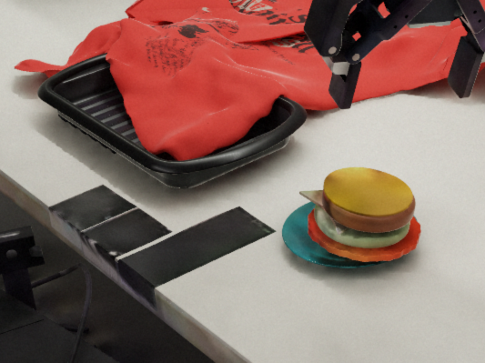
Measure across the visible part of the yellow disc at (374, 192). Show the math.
Real size: about 6.4 cm
Edges: (323, 184), (413, 199)
Size in pixels = sqrt((413 - 323)^2 + (199 - 184)^2) = 91 px
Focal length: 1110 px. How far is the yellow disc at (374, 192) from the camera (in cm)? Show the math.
Depth = focal length * real size / size in pixels = 1110 * 6.4 / 91 = 78.1 cm
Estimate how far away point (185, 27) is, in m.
1.08
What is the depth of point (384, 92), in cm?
101.4
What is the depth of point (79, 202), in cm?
88.1
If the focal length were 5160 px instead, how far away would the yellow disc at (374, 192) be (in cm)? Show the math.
Depth = focal length * real size / size in pixels = 5160 * 6.4 / 91 = 362.9 cm
